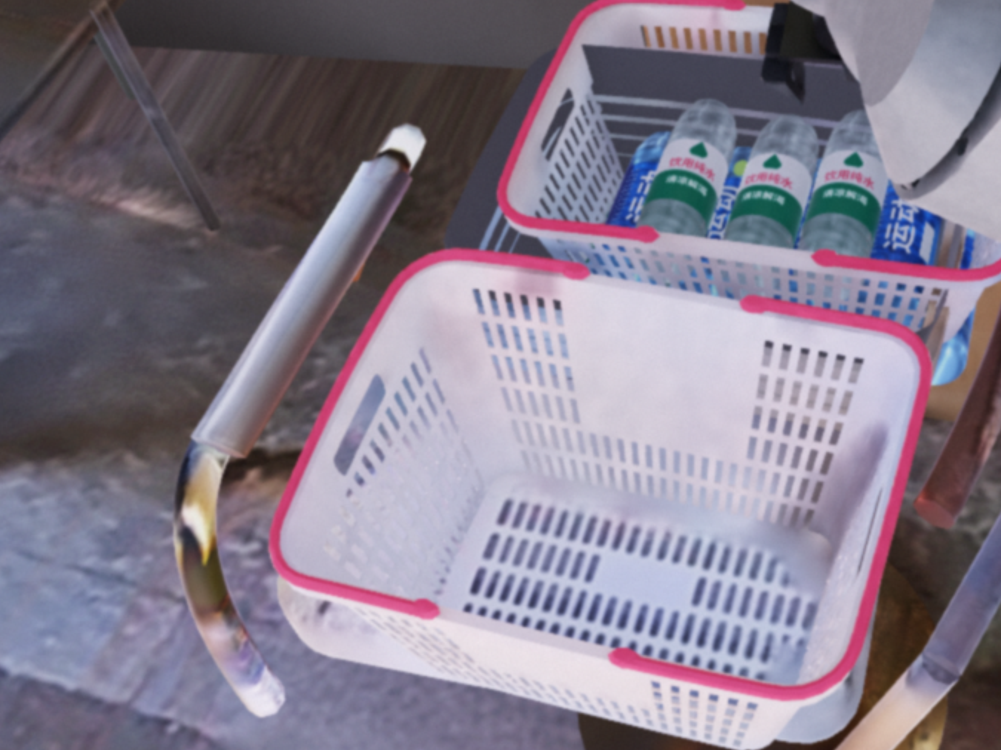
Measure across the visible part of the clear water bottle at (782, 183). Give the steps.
Actual span: about 6.1 cm
Opposite edges: (744, 173), (809, 191)
Span in pixels = sqrt((809 - 744)^2 + (191 - 173)^2) = 67 px
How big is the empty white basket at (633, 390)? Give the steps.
Actual span: about 44.1 cm
Opposite edges: (320, 412), (888, 554)
Span in pixels = sqrt((888 - 320)^2 + (554 - 412)^2) = 585 px
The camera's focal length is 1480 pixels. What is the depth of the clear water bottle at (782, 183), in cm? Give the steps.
Depth = focal length * actual span / span in pixels = 1480 * 6.1 / 67 = 134.7 cm
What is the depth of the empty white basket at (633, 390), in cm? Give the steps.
Depth = focal length * actual span / span in pixels = 1480 * 44.1 / 585 = 111.6 cm
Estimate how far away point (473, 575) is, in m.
1.282
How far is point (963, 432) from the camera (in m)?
1.056
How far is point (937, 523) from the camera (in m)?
1.040
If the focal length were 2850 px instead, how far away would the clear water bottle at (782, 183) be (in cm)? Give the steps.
Depth = focal length * actual span / span in pixels = 2850 * 6.1 / 67 = 259.5 cm
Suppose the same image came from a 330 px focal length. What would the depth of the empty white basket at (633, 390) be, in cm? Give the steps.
Depth = focal length * actual span / span in pixels = 330 * 44.1 / 585 = 24.9 cm
